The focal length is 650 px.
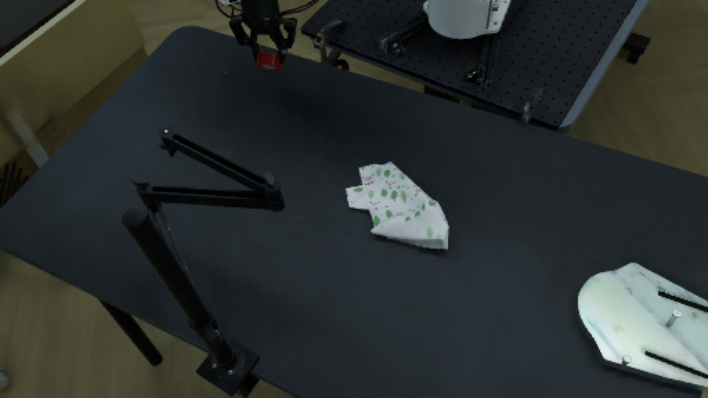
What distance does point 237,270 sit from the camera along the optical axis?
1176mm

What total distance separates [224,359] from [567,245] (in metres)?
0.621

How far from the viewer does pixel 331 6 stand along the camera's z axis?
5.241 feet

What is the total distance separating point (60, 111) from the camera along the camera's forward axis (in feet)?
7.512

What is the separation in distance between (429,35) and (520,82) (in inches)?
9.88

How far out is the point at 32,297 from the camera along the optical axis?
6.681ft

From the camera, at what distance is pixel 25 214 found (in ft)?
4.244

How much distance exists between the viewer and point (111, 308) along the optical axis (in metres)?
1.577

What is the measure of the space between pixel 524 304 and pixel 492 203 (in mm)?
212

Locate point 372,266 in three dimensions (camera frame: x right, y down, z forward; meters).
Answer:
(0.033, 0.120, 1.158)

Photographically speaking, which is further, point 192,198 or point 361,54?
point 361,54

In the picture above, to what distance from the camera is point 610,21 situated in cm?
148.8

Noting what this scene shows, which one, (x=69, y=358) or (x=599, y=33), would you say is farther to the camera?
(x=69, y=358)

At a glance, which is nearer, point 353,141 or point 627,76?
point 353,141

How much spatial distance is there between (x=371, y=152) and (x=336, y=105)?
0.512 feet

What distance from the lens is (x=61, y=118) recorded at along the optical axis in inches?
91.21

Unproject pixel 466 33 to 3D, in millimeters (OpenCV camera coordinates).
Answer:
(246, -361, 1415)
